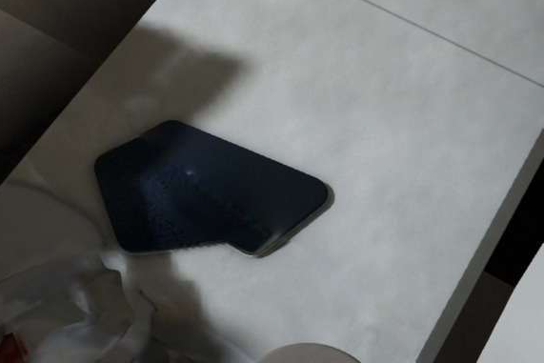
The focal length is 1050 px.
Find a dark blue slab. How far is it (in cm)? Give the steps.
Position in the image: (175, 177)
Edge pixels: (99, 185), (327, 189)
Apparent size = √((327 − 99)² + (189 − 185)²) = 228 px
Physical size ≈ 28.2 cm
Distance = focal length × physical size / apparent size = 1050 × 28.2 / 228 = 129.9 cm
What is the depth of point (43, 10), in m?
2.625
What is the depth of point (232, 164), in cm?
131.4
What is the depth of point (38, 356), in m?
1.140
